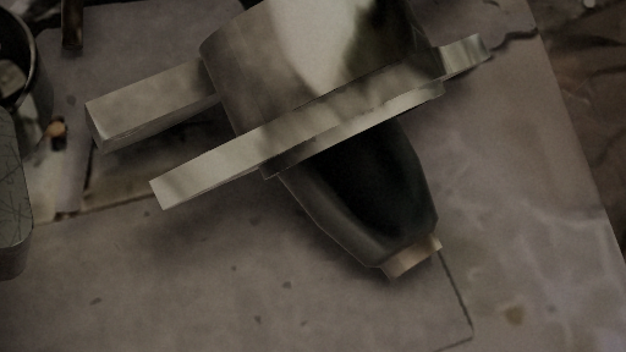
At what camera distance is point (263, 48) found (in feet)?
0.914

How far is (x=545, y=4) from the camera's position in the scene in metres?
0.991

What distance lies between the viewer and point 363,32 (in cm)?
27.9

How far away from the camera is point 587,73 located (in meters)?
0.945

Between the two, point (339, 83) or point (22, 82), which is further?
point (22, 82)

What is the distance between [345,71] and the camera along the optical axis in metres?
0.275

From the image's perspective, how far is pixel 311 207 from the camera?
0.311 meters

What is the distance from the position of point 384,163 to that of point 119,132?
89mm

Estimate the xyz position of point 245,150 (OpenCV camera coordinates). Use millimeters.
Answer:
(-21, -8, 280)

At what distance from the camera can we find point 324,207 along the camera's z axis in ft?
1.003

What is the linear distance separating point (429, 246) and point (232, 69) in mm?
89

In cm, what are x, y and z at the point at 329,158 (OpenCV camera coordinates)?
(0.5, -0.6, 30.1)

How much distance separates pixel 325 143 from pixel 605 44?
760 millimetres

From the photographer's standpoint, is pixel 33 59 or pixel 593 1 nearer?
pixel 33 59

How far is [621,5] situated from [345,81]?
0.801 meters

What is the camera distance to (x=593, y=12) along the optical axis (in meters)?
0.985

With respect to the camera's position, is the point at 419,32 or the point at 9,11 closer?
the point at 419,32
